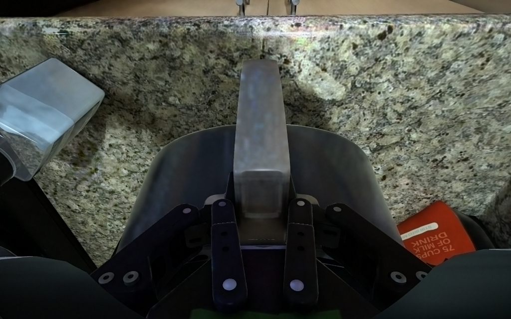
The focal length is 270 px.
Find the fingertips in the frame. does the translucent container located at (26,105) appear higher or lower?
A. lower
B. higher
B.
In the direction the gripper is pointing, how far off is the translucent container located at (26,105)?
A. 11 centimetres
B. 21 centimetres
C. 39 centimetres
A.
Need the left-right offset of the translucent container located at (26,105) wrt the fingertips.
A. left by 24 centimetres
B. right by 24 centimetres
A.
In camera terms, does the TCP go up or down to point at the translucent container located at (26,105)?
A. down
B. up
B.
